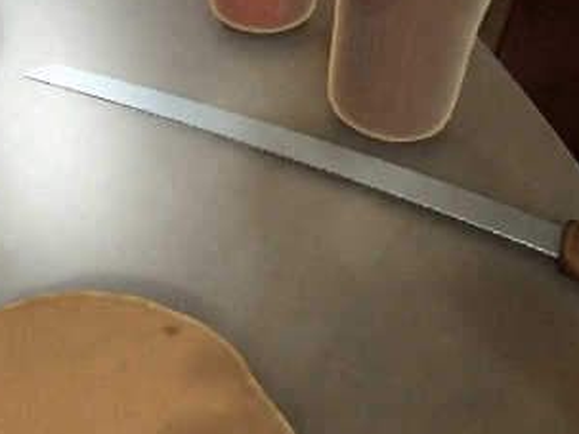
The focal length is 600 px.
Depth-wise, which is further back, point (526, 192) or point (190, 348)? Point (526, 192).
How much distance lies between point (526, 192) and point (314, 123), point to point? 13cm.
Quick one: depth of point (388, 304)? 28cm.
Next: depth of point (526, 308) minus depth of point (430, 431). 5cm.
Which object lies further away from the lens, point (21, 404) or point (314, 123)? Point (314, 123).
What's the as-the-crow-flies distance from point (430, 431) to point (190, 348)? 11cm.
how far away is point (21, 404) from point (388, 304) 17cm.
